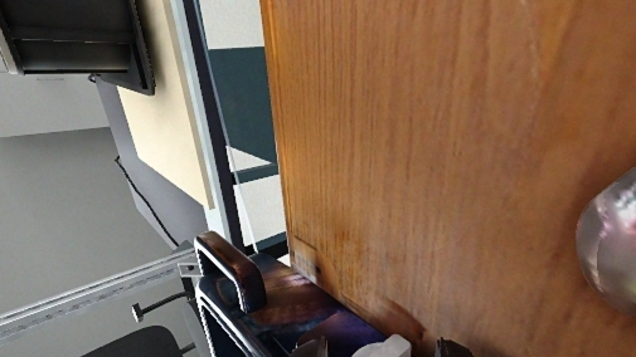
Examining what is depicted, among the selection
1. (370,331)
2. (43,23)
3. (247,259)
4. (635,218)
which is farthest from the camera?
(43,23)

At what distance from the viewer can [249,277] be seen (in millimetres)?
161

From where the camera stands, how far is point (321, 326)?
0.15 meters

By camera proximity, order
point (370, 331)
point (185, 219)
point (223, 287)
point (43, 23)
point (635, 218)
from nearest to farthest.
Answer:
1. point (635, 218)
2. point (370, 331)
3. point (223, 287)
4. point (43, 23)
5. point (185, 219)

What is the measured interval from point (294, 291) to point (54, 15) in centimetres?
22.8

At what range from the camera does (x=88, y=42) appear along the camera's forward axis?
260 mm

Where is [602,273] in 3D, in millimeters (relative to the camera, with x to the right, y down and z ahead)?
(61, 20, 58)

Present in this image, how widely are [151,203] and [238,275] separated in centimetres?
44.9

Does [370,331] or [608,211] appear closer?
[608,211]

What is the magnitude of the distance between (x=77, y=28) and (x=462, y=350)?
0.971 feet

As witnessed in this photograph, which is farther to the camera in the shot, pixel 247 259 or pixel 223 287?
pixel 223 287

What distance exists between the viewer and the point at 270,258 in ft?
0.71

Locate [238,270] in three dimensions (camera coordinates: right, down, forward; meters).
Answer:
(-0.037, 0.047, 0.162)

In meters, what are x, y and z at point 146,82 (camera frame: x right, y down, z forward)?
(-0.126, -0.070, 0.282)

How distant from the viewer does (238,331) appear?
0.16 m

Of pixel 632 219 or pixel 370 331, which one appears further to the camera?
pixel 370 331

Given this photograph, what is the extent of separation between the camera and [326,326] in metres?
0.14

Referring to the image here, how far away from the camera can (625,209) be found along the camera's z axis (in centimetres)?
5.1

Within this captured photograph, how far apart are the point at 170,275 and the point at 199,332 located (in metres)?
1.61

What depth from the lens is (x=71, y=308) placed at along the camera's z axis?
0.34 m

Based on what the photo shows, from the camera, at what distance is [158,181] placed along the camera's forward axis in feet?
1.54

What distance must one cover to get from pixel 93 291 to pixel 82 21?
9.52 inches

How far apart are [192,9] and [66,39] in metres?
0.08
